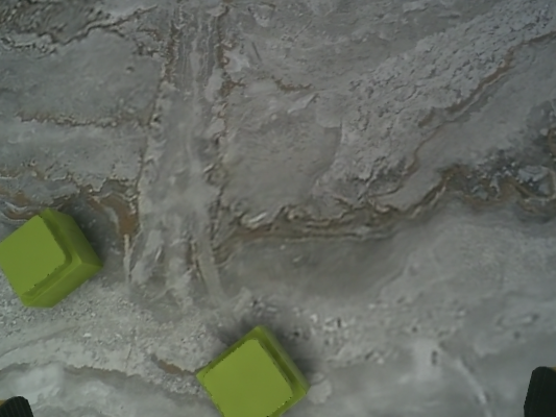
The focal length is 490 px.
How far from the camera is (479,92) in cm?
21.9

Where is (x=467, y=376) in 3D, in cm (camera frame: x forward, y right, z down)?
(19.5, 7.6, 6.7)

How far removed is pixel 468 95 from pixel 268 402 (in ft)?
0.515

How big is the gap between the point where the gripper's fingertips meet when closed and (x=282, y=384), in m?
0.090

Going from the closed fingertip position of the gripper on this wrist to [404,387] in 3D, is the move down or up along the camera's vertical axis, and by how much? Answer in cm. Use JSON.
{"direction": "down", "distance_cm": 3.6}

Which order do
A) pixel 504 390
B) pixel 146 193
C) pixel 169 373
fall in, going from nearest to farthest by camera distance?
pixel 504 390
pixel 169 373
pixel 146 193

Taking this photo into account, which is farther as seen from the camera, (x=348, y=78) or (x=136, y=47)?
(x=136, y=47)

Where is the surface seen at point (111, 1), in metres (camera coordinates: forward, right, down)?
(0.261, -0.090, -0.111)

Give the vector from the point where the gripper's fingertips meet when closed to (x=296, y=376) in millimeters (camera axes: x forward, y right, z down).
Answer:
(93, 6, 29)

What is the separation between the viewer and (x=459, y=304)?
20.1cm

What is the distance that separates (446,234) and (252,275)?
0.086 m

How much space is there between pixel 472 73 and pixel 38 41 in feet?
0.733

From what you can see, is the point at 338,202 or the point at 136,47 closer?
the point at 338,202

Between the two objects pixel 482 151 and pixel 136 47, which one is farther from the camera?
pixel 136 47

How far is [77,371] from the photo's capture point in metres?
0.219

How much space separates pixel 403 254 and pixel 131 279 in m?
0.123

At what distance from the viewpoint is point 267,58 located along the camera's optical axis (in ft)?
0.784

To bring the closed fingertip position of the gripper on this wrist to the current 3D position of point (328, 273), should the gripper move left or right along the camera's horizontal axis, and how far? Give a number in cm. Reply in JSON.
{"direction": "right", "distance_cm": 2.0}

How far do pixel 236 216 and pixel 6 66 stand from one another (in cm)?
15.5

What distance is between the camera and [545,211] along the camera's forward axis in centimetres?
20.4

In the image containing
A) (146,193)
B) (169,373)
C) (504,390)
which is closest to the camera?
(504,390)

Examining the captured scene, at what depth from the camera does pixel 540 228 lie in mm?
203

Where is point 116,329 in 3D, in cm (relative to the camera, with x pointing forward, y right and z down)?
(22.1, -7.3, 5.5)

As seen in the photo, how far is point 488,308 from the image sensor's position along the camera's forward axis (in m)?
0.199

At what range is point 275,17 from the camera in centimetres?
24.3

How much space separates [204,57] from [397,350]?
165 millimetres

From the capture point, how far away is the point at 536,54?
0.219 meters
